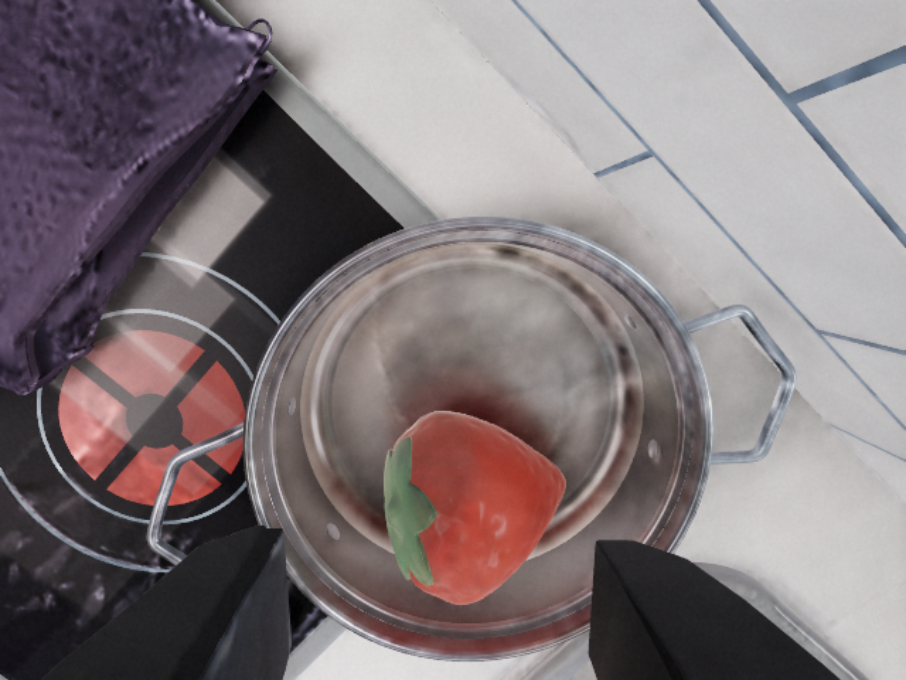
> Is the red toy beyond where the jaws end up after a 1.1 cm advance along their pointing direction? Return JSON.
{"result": true}
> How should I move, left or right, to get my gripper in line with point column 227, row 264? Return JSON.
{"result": "left"}
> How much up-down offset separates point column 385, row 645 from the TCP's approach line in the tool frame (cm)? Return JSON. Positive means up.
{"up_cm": -3}
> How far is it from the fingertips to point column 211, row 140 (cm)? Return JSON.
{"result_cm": 11}
